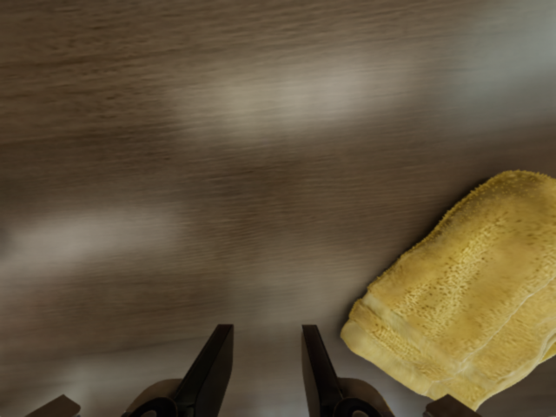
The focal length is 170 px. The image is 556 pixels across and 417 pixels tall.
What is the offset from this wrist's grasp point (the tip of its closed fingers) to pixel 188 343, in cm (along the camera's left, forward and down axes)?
(8.1, 8.0, 6.5)

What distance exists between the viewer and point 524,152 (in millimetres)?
122

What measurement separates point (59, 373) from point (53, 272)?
119 mm

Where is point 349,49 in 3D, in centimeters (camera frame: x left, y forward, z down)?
(-4.7, 10.8, -10.4)

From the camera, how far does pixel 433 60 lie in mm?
109

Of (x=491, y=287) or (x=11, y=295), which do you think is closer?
(x=491, y=287)

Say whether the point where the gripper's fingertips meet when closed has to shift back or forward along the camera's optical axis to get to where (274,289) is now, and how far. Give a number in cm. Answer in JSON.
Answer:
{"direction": "forward", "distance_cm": 6.7}

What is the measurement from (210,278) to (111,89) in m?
0.15

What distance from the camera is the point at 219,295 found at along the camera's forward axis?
0.15 metres

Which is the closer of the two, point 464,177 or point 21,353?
point 464,177

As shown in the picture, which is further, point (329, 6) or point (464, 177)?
point (464, 177)

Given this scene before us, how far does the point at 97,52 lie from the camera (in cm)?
10.8

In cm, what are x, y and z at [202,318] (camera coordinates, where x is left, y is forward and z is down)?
(7.0, 15.4, 10.2)

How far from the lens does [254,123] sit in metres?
0.12

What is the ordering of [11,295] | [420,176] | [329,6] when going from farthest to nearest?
1. [11,295]
2. [420,176]
3. [329,6]

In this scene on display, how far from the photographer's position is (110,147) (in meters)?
0.12

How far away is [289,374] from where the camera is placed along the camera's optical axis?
0.555 feet

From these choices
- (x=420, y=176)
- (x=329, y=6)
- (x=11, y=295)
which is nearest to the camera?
(x=329, y=6)

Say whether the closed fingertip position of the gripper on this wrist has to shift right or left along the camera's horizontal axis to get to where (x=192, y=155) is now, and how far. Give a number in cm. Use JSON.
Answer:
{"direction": "left", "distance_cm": 5.8}

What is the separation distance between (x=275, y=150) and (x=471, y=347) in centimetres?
20.9

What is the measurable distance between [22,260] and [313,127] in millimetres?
263

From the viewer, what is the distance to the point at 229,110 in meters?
0.12

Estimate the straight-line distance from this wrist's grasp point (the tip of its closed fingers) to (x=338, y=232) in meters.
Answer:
0.09

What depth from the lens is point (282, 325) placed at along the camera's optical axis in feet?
0.51

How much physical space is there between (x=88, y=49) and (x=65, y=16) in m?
0.02

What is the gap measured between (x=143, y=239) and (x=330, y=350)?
0.20 m

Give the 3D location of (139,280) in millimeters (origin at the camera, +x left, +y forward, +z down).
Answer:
(121, 145, 63)
